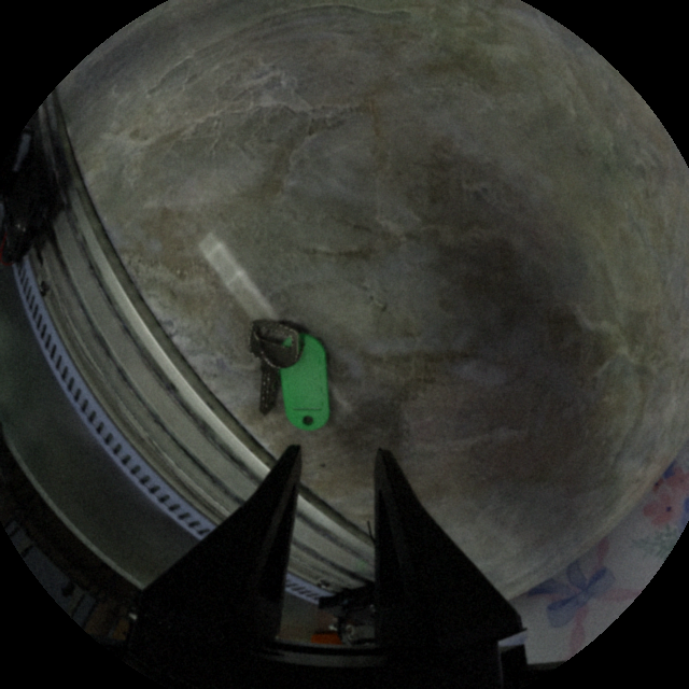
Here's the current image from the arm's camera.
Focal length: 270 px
Straight-line distance, the surface at x=530, y=343 to the surface at x=529, y=384? Give it in m.
Answer:
0.025m
how far is it the surface at x=448, y=240 to the surface at x=552, y=245
Give it in m.
Answer:
0.065m
How far is the surface at x=552, y=245 from me, looking through this camera? Give it in m.
Answer:
0.105m
